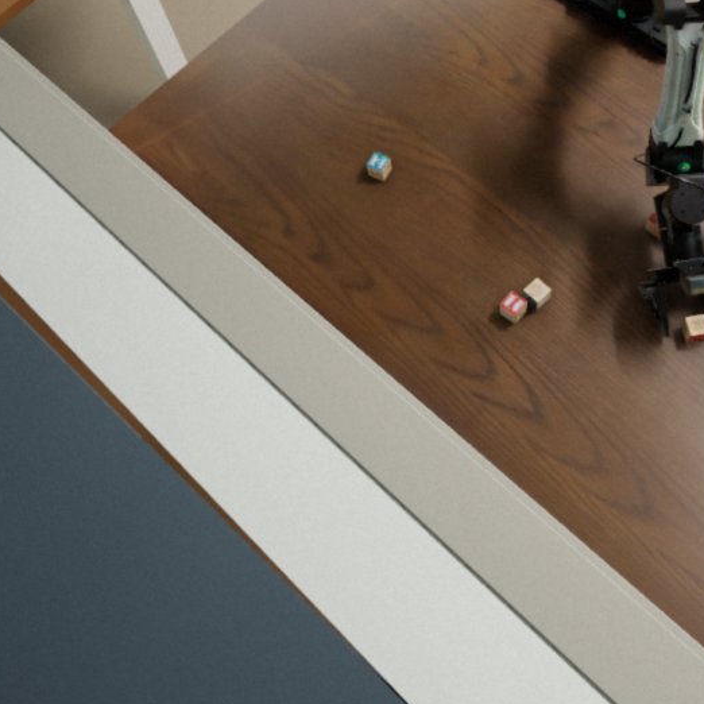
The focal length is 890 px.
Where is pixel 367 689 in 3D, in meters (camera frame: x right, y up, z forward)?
(0.015, -0.315, 0.851)

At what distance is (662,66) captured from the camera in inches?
58.12

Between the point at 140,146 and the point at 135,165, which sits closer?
the point at 135,165

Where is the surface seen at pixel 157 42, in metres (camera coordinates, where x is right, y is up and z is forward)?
(-0.489, 0.776, 2.193)

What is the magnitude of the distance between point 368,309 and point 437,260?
13.5cm

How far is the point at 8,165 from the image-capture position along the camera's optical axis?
1.148 metres

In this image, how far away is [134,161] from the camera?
1097 mm

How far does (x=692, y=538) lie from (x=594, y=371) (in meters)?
0.263

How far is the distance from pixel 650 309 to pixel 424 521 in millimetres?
625

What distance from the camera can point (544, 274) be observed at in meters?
1.360

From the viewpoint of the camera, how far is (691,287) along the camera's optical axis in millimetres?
1181

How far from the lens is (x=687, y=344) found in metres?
1.286

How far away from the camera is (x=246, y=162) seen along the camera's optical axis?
59.72 inches

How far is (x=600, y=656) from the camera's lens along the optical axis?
0.803 meters

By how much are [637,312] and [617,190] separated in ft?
0.704

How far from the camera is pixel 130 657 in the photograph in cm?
89.3

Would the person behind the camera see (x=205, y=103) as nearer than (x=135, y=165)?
No

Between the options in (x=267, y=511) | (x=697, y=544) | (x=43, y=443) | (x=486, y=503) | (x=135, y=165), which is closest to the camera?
(x=486, y=503)

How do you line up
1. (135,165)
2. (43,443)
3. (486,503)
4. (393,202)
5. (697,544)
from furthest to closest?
(393,202) > (697,544) > (135,165) > (43,443) > (486,503)

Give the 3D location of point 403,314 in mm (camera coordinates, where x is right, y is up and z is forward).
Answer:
(80, 58, 1366)

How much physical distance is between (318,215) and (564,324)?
0.437 m

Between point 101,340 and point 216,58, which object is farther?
point 216,58

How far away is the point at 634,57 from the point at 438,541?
1.010m
